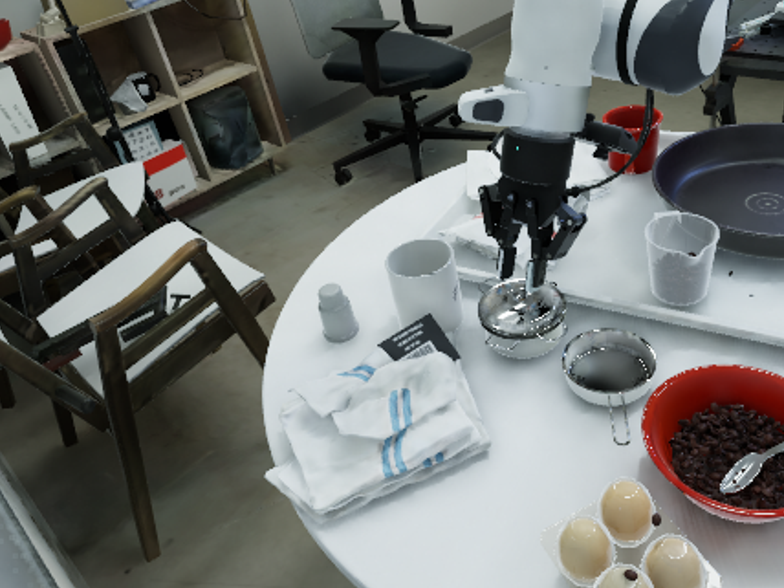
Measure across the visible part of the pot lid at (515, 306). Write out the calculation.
True size ≈ 9.2 cm
Edges: (480, 306), (561, 306)
Size in the image = 561 − 480 = 81 px
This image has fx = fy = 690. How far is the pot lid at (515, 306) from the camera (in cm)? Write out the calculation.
Depth = focal length × true size / size in the image = 690 × 9.2 / 81 = 78.4 cm
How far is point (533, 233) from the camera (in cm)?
73.2
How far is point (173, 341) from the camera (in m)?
1.43
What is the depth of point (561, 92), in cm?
66.9
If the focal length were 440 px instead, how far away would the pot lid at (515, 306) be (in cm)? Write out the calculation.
Depth = focal length × true size / size in the image = 440 × 9.2 / 81 = 50.0 cm
